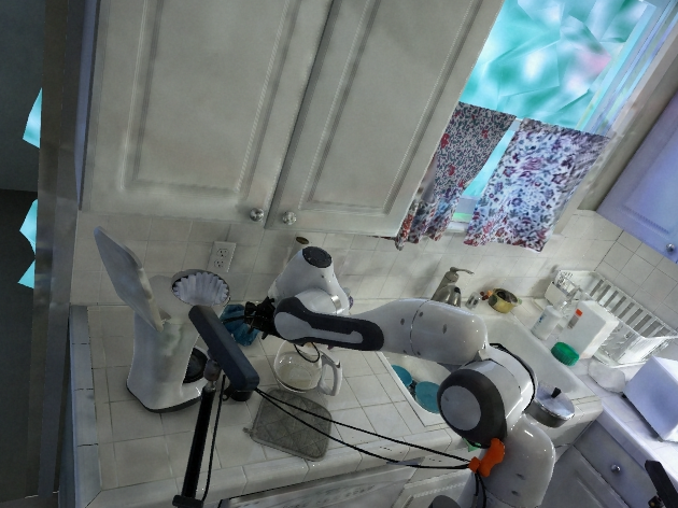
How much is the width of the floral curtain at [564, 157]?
From the image, the width of the floral curtain at [564, 157] is estimated at 47.7 centimetres.
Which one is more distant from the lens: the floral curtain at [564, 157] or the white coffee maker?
Between the floral curtain at [564, 157] and the white coffee maker, the more distant from the lens is the floral curtain.
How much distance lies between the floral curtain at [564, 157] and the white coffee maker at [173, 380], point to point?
The floral curtain at [564, 157] and the white coffee maker at [173, 380] sit about 152.3 centimetres from each other.
